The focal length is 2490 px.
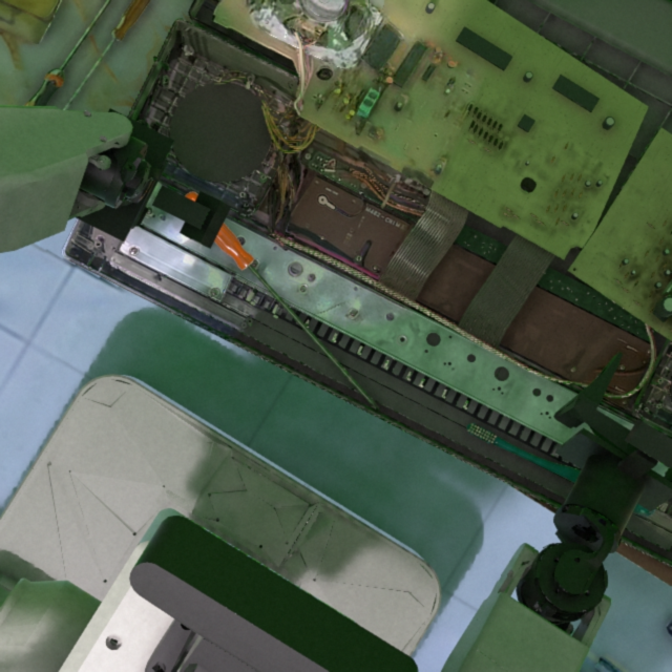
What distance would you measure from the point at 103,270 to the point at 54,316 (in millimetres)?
847

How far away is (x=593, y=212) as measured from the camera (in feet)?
7.584

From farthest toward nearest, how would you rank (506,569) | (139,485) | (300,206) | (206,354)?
(206,354)
(139,485)
(300,206)
(506,569)

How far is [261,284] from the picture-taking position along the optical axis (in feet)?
7.675

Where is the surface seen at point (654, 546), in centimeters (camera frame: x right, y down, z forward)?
(30.4, 20.1, 237.2)

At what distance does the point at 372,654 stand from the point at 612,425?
79.7cm

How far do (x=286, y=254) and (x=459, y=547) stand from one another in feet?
3.135

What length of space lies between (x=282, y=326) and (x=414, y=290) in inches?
5.10

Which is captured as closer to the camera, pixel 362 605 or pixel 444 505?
pixel 362 605

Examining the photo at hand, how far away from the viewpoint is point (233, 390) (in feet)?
10.495

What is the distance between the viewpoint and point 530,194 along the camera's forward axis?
7.571ft

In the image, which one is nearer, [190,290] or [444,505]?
[190,290]

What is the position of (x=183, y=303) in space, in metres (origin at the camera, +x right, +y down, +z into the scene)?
(-0.145, -0.030, 2.360)

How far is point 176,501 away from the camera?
294.2 cm

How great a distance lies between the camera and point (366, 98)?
229.3 centimetres

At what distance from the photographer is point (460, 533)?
126.23 inches

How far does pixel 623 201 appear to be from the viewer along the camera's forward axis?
231.6 centimetres
